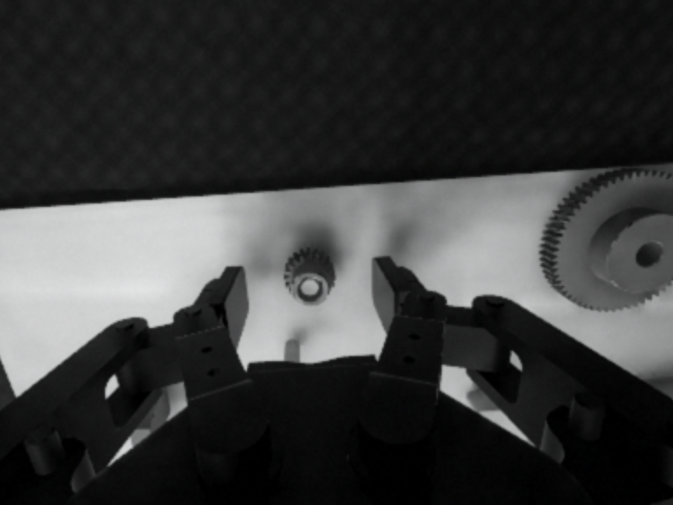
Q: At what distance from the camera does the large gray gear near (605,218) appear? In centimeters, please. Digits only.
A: 15.9
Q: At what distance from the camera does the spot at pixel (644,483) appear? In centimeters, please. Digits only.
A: 6.5
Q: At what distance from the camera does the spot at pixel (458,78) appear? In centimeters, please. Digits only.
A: 15.1
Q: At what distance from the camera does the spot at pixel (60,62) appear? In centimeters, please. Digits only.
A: 13.4
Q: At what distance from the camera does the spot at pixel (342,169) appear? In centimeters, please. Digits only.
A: 15.8
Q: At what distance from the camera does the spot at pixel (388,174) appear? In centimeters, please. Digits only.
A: 16.1
